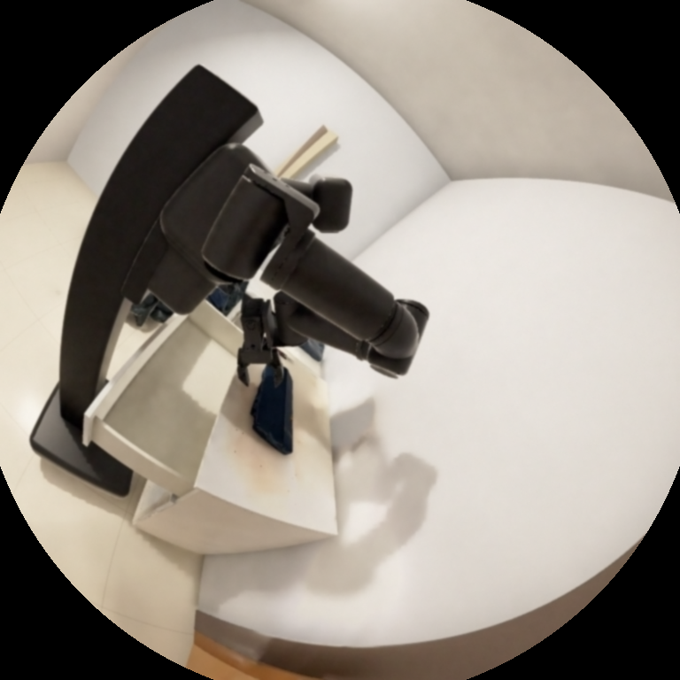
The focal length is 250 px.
Can you tell how far the dark denim jeans located at (x=276, y=417) is from the camera?

666 millimetres

Can you tell how far point (x=419, y=216) is from the camera?

1914 millimetres

Can you tell how far point (x=382, y=384) is from the camera?

941 millimetres

